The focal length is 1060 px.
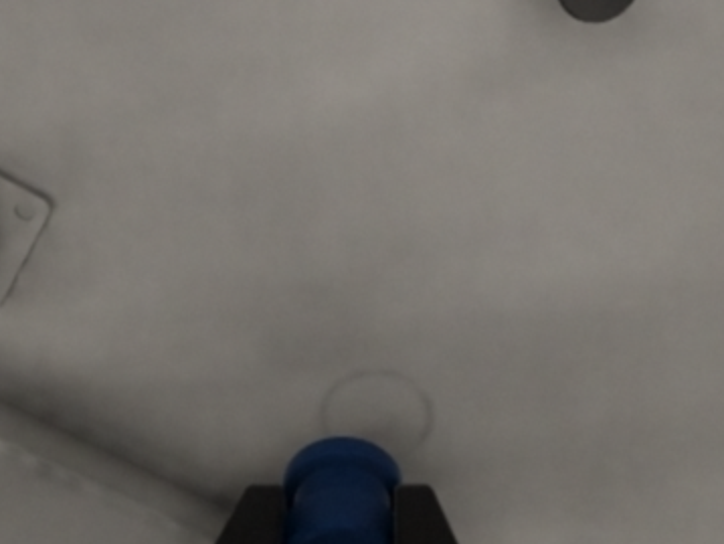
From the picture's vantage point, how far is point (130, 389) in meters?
0.14

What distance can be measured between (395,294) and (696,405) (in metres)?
0.04

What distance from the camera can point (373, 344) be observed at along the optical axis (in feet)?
0.44

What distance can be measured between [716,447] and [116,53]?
92 mm

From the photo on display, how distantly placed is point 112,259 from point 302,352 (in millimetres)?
26

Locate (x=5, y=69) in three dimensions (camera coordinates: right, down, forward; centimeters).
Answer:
(-4.0, -2.3, 11.9)

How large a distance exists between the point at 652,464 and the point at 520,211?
0.04 meters

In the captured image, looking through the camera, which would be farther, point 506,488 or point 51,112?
point 506,488

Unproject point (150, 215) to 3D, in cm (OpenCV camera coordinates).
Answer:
(-2.5, -0.7, 12.7)

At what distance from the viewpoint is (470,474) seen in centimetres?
14.3

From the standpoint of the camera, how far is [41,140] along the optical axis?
123 millimetres

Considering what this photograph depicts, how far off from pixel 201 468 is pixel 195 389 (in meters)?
0.01

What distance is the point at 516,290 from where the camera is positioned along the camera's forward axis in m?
0.13

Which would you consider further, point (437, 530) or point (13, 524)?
point (13, 524)

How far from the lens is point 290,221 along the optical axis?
0.416ft

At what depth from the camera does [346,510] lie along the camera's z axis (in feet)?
0.37

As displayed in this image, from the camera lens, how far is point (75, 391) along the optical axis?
138mm

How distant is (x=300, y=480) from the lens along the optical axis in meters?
0.12

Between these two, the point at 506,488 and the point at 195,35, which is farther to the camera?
the point at 506,488

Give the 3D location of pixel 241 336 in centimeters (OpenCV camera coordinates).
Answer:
(-1.5, 0.8, 13.4)

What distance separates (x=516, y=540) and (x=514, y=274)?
4.2cm
